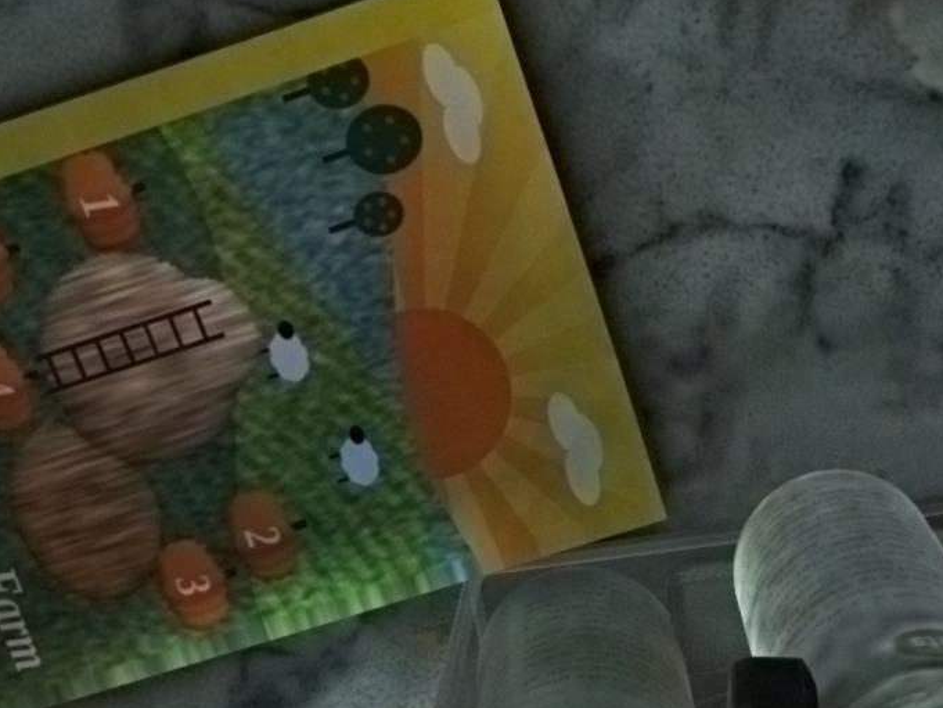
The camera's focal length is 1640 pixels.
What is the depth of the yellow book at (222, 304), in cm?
36.8
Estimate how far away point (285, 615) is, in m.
0.393
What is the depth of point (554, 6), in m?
0.366
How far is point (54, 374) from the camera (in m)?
0.380
